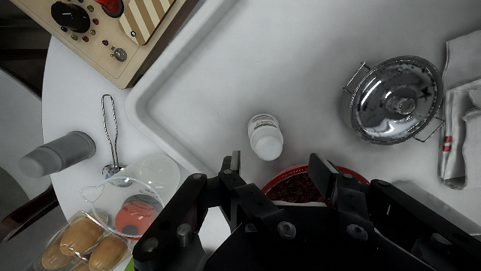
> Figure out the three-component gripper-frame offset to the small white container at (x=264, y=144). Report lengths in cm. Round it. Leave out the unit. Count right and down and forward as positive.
-1, -1, +2
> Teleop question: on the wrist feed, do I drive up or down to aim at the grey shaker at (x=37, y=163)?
down
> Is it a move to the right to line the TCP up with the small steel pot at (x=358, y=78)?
yes
